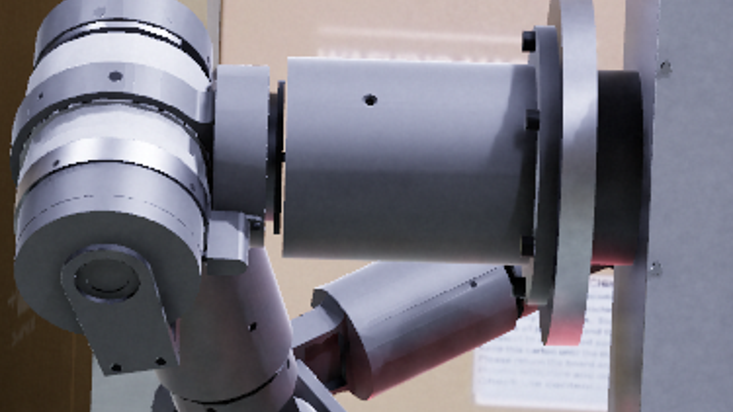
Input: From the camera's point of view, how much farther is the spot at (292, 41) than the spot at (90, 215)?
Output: 1.16 m.
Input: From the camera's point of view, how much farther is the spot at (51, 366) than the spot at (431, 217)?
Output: 2.10 m.
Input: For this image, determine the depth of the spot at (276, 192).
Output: 1.77 m.
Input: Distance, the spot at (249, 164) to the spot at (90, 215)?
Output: 0.08 m.
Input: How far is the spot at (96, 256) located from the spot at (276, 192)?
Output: 0.09 m.
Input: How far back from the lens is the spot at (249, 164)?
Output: 1.76 m.
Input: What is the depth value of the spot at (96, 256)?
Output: 1.73 m.
